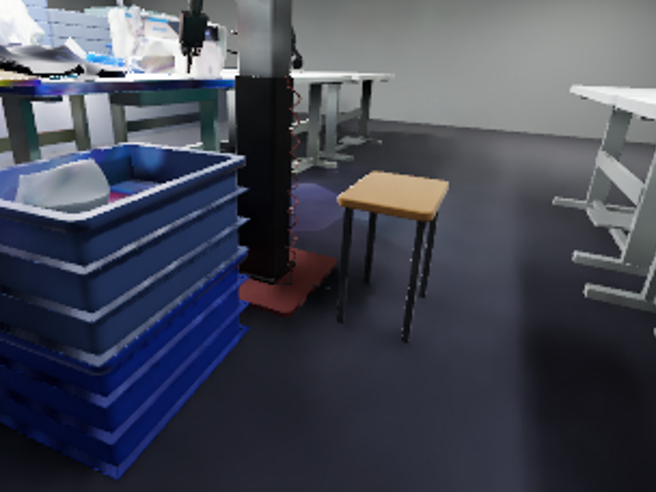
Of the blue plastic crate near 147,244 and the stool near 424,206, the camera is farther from the stool.
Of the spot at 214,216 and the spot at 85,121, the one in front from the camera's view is the spot at 214,216.
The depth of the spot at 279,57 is 4.1 feet.
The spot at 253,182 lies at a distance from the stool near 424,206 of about 2.0 feet.
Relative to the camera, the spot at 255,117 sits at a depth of 4.3 feet.
